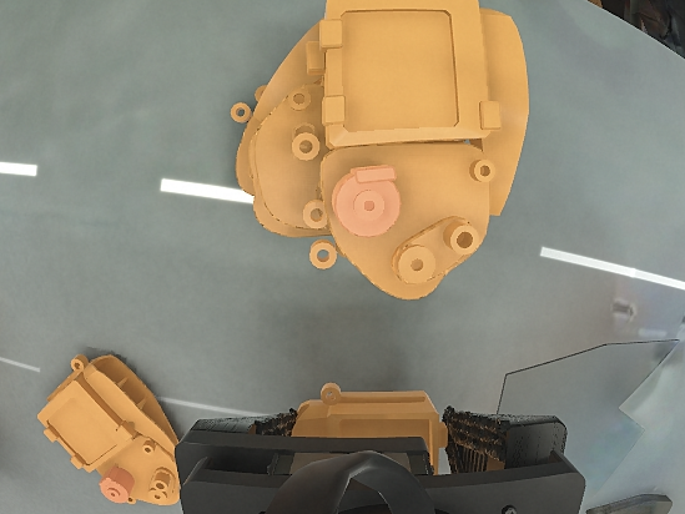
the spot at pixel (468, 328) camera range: 23cm
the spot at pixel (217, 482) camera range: 9cm
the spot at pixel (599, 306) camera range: 23cm
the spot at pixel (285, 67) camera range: 14cm
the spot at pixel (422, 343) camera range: 23cm
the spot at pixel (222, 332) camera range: 21cm
